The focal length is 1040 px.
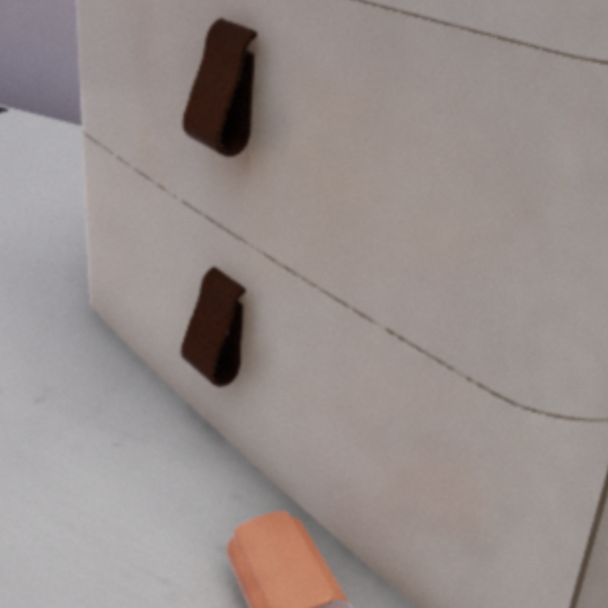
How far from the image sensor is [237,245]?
329mm

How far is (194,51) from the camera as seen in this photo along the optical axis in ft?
1.075

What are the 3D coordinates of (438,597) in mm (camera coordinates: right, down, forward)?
(37, 80, 283)

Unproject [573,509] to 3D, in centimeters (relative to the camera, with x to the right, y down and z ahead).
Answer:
(6.4, 5.0, 25.3)

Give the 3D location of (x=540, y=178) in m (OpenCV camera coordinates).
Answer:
(0.048, -0.025, 0.228)

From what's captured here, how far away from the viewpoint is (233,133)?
1.028 feet

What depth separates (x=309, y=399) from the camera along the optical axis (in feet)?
1.028

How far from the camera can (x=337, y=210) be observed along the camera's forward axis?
0.932 ft

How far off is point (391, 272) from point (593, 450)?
6.6 centimetres

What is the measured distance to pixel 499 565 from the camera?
26.5 cm

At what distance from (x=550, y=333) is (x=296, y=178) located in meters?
0.092

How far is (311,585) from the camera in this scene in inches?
10.54

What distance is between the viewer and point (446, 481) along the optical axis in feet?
0.887

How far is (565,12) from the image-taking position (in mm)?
215
